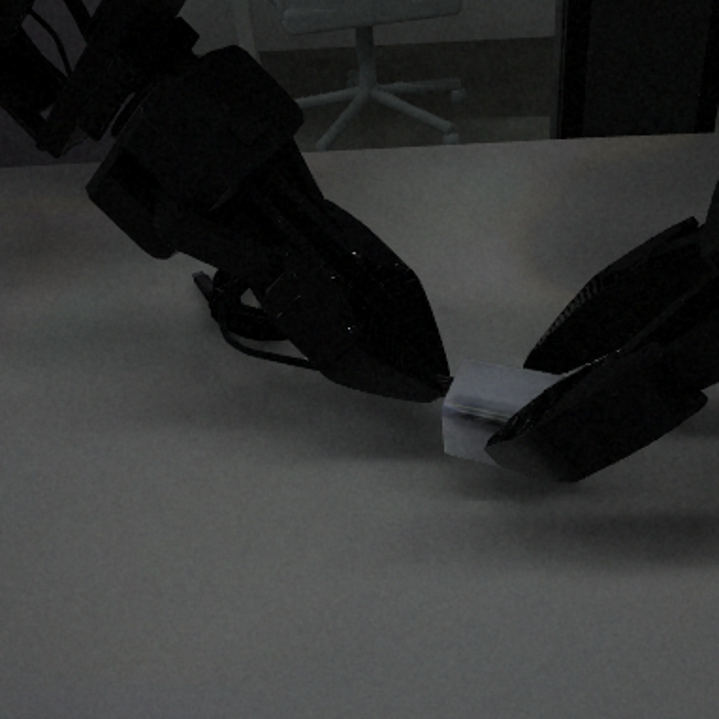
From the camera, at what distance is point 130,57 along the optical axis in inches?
14.12

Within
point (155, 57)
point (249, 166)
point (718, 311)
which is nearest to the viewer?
point (718, 311)

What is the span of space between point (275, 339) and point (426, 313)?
0.146 meters

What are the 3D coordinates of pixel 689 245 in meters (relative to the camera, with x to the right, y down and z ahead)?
(0.124, -0.043, 0.342)

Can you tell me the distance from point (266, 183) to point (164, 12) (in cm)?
7.7

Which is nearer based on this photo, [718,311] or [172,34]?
[718,311]

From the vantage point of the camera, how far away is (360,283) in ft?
1.343

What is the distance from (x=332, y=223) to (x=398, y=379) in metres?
0.075

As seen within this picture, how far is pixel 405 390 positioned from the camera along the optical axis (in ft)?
1.329

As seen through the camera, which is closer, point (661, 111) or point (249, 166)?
point (249, 166)

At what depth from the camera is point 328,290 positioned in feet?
1.261

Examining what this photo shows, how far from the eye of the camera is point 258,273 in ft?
1.261

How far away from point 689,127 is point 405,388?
0.586 m

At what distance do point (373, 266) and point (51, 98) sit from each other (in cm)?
16.2

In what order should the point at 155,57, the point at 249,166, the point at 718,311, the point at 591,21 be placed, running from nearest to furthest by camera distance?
the point at 718,311 → the point at 249,166 → the point at 155,57 → the point at 591,21

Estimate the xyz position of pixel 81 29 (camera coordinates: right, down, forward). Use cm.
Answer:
(-11.4, -13.5, 38.1)

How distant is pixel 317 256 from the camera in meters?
0.390

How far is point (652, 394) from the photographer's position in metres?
0.299

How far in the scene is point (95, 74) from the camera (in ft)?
1.205

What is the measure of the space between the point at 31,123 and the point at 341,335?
16.4 cm

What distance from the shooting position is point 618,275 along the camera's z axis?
383 mm

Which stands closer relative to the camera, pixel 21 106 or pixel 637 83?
pixel 21 106

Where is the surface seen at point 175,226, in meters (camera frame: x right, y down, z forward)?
(-0.072, -0.052, 0.364)
